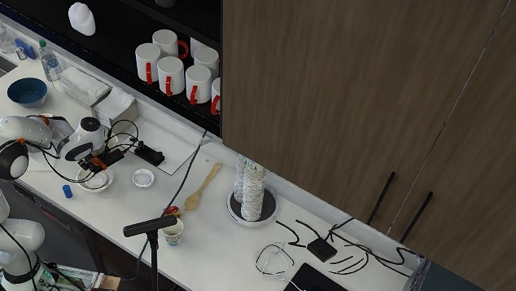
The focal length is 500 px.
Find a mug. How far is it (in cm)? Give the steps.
Position in the image: (197, 95)
Endpoints: (198, 65), (198, 103)
Span in the image = 103 - 65 = 38 px
True span ≈ 12.1 cm
Distance = focal length · true span / span in the image = 500 · 12.1 / 38 = 159.2 cm
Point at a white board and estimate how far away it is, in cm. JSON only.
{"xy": [155, 134], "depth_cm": 236.7}
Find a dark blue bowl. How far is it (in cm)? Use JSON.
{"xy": [28, 90], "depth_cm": 242.1}
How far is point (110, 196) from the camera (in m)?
2.141
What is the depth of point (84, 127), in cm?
179.4
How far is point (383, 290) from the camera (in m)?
2.045
